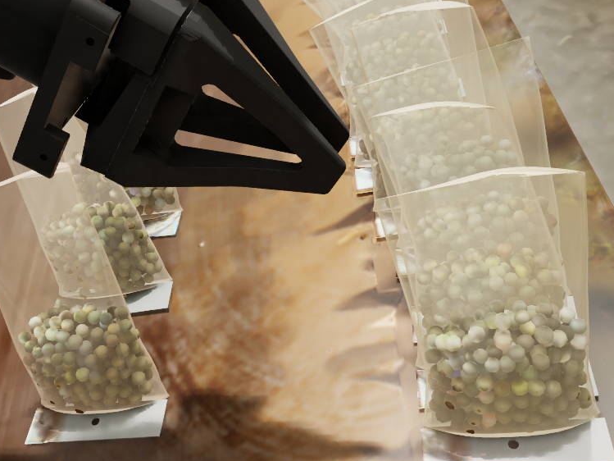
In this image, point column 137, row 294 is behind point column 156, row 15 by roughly 24.8 centimeters.
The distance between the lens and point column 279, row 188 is 26.2 centimeters.
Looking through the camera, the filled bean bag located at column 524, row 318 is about 30.0 centimeters away.
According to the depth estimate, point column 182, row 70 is 22.1 centimeters from the camera.
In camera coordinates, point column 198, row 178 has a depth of 25.4 centimeters.
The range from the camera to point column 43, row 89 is 21.0 centimeters.
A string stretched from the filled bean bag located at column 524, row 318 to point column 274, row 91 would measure 14.3 centimeters.
